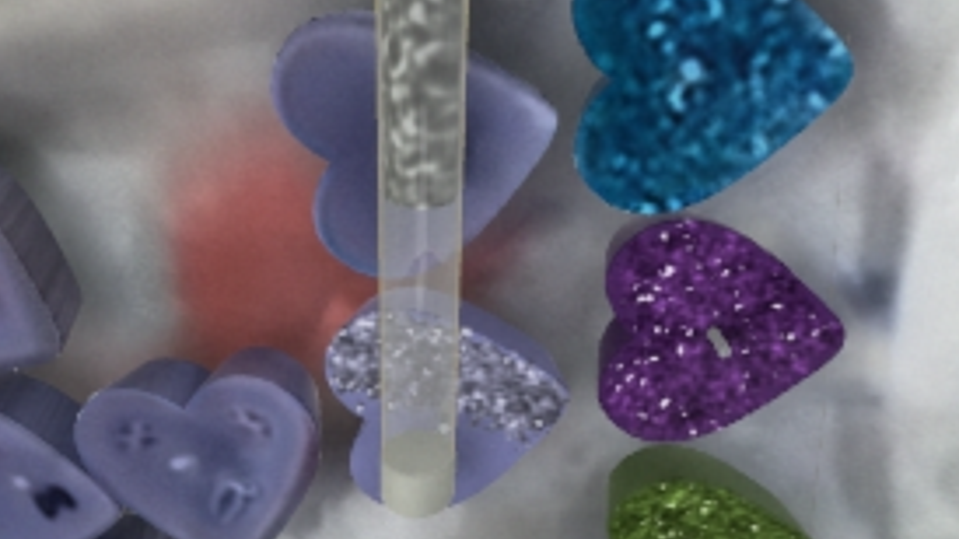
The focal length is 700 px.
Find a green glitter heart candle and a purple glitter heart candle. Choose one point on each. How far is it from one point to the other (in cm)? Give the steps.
Green glitter heart candle: at (673, 502), depth ≈ 11.7 cm
Purple glitter heart candle: at (691, 365), depth ≈ 10.9 cm
Difference in the image plane ≈ 2.4 cm
Depth difference = 11.7 − 10.9 = 0.8 cm
Distance = √(difference in the image plane² + depth difference²) = √(2.4² + 0.8²) = 2.5 cm
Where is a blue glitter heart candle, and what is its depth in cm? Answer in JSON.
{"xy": [719, 110], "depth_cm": 9.6}
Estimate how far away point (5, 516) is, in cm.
11.9
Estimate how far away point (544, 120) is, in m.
0.10
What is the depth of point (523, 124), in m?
0.10
